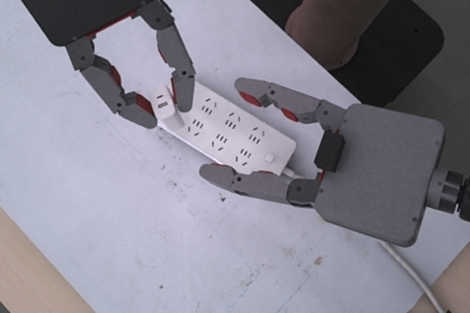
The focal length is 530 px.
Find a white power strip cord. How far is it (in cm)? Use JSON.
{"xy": [438, 306], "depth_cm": 76.6}
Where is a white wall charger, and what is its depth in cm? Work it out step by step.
Location: (160, 101)
Opposite edges: (155, 88), (177, 131)
Span in pixels = sqrt((177 - 155)^2 + (131 - 88)^2) = 48 px
Actual span: about 6.7 cm
Distance from the camera = focal length * actual span / span in pixels = 530 * 6.7 / 48 = 74.0 cm
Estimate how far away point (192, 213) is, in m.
0.796
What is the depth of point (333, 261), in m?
0.784
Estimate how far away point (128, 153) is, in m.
0.814
